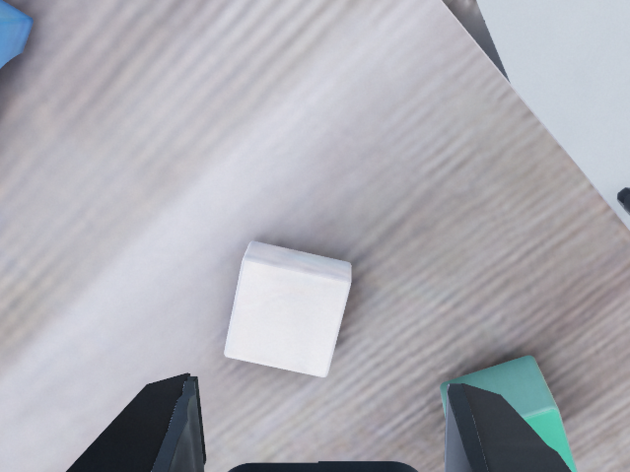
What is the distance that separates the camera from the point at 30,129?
19.4cm

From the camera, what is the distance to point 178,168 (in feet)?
0.64

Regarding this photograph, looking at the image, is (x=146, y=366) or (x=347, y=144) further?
(x=146, y=366)

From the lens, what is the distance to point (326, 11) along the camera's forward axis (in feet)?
0.59

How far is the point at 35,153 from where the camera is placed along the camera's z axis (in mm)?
196

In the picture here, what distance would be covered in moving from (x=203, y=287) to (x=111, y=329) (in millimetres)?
31

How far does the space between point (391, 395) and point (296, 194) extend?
6.9cm

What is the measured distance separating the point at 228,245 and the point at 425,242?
0.182 ft

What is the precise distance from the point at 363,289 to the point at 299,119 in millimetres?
51

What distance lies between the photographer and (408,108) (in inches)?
7.40

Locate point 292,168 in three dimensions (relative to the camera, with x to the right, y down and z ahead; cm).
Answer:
(-0.6, -1.8, 19.4)

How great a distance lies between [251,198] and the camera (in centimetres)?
19.7

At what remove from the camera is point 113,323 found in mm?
211

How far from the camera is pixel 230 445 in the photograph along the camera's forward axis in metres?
0.22

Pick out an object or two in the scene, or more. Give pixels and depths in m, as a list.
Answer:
- white block (289,315): 0.191 m

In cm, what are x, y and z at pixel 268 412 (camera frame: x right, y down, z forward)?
(-1.4, 5.4, 21.8)

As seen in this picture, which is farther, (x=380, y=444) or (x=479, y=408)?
(x=380, y=444)

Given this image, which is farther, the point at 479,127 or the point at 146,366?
the point at 146,366
